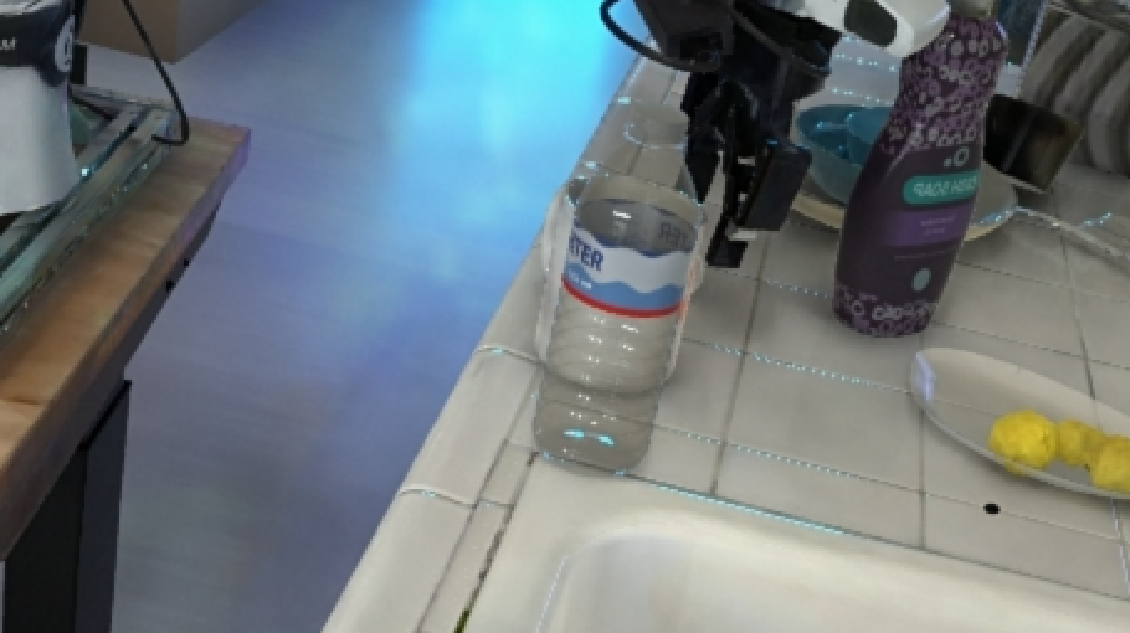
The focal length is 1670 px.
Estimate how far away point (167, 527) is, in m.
2.248
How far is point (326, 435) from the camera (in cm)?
252.3
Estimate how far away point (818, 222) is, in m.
1.241
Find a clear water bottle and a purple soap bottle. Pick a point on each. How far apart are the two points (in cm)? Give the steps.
Clear water bottle: pixel (599, 371), depth ≈ 83.4 cm
Purple soap bottle: pixel (907, 202), depth ≈ 104.1 cm
Gap in the image plane ≈ 20.6 cm
Depth gap = 104.1 − 83.4 = 20.7 cm
Total distance = √(gap in the image plane² + depth gap²) = √(20.6² + 20.7²) = 29.2 cm
